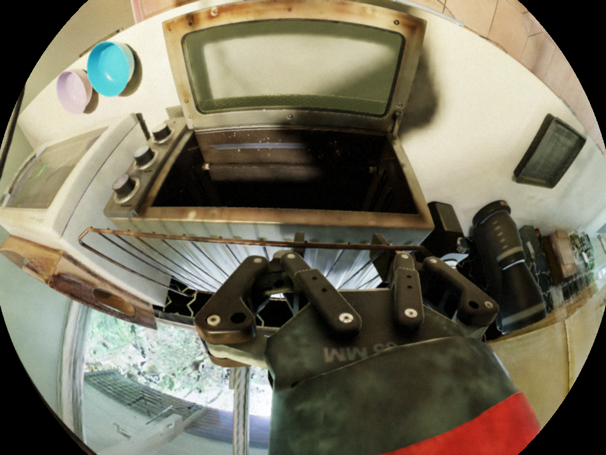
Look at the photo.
**Question:** Along the viewing direction, how far away is the spot at pixel (199, 178)?
A. 34.6 centimetres
B. 17.5 centimetres
**Answer:** A

**Question:** Distance of the brown wooden tray @ (135, 311) from the lens?
A. 282.8 centimetres
B. 144.3 centimetres
C. 73.7 centimetres
D. 37.6 centimetres
**Answer:** D

**Question:** Guess how far the blue bowl @ (113, 74) is from the lens.
A. 12.2 centimetres
B. 22.6 centimetres
C. 6.6 centimetres
**Answer:** B

**Question:** Between the black baking tray @ (532, 170) and the spot at pixel (449, 34), which is nearer the lens?
A. the spot at pixel (449, 34)
B. the black baking tray @ (532, 170)
**Answer:** A

**Question:** What depth does the camera see the spot at pixel (300, 303) at?
A. 4.4 centimetres
B. 9.9 centimetres
C. 6.6 centimetres
**Answer:** B

